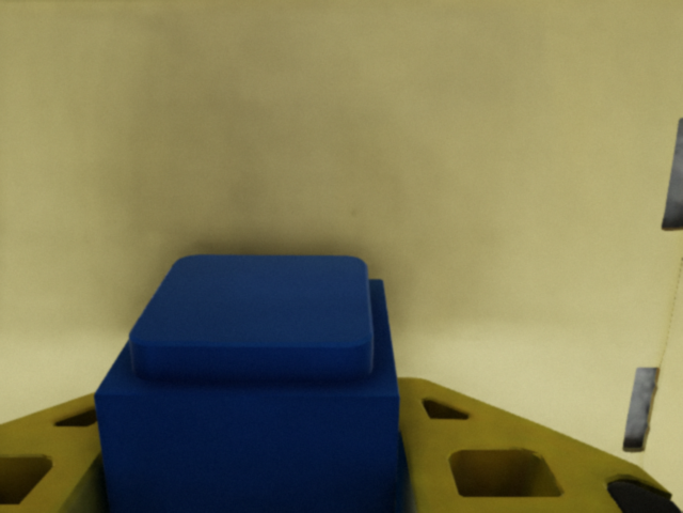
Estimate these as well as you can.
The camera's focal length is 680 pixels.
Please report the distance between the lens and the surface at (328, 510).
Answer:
approx. 7.5 cm
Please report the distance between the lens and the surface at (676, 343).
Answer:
approx. 12.2 cm
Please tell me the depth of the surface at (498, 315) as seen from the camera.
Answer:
approx. 11.9 cm
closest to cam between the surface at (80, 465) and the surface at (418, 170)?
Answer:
the surface at (80, 465)
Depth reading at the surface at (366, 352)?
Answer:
approx. 7.3 cm
